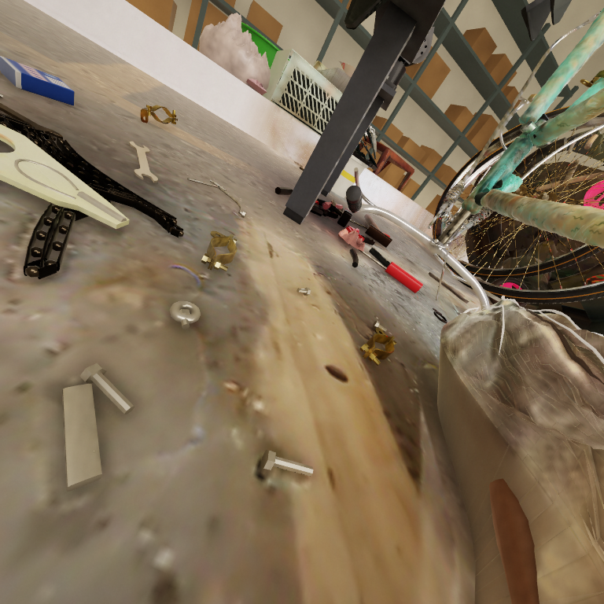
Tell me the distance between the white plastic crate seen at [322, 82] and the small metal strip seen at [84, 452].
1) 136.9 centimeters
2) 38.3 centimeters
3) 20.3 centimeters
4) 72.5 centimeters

1)

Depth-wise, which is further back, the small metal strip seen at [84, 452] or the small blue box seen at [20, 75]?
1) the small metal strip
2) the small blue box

2)

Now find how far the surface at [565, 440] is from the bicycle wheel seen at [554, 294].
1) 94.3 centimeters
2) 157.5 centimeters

1)

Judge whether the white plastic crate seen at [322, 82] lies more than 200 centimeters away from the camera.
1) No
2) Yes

1)

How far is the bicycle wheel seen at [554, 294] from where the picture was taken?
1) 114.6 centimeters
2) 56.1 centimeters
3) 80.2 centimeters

3)

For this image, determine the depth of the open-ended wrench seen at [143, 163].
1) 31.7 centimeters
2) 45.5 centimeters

1)

